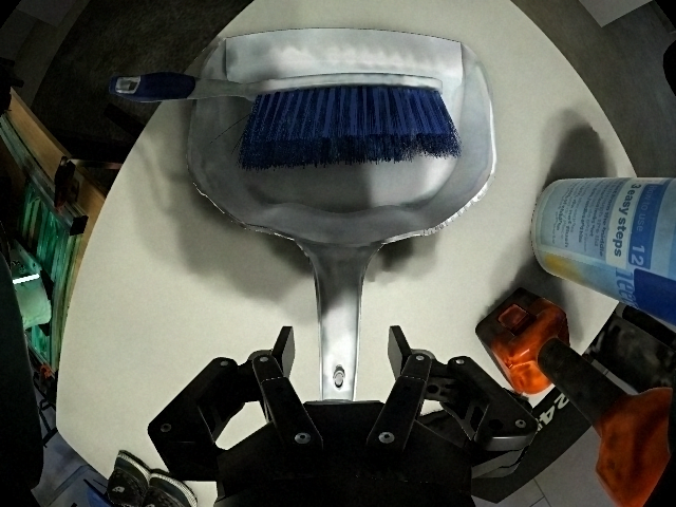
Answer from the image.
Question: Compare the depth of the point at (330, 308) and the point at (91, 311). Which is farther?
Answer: the point at (91, 311)

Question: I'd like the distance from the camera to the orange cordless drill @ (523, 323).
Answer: approx. 21.4 centimetres

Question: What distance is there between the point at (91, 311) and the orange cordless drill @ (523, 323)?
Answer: approx. 50.7 centimetres

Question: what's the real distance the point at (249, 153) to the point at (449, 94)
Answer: approx. 18.4 centimetres

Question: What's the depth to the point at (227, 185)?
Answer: approx. 21.1 centimetres

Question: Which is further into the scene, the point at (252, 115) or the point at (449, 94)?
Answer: the point at (449, 94)

